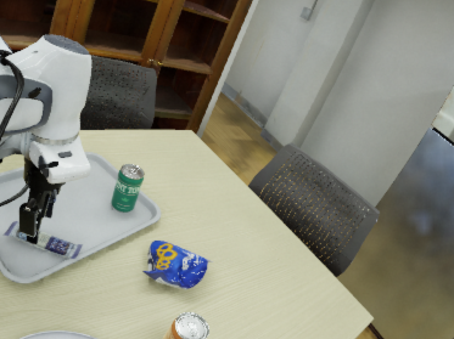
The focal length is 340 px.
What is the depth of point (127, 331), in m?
0.533
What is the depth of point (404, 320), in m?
1.440
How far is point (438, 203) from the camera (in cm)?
134.7
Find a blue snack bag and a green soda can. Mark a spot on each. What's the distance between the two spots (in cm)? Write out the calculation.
Blue snack bag: at (166, 271), depth: about 61.4 cm
Green soda can: at (130, 185), depth: about 72.5 cm
Gap across the image: about 17.8 cm
Depth gap = 72.5 - 61.4 = 11.1 cm
Distance = sqrt(gap across the image^2 + depth gap^2) = sqrt(17.8^2 + 11.1^2) = 21.0 cm
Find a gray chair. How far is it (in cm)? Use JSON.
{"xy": [264, 175], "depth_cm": 119.2}
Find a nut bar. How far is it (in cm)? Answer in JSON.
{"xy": [43, 242], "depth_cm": 59.5}
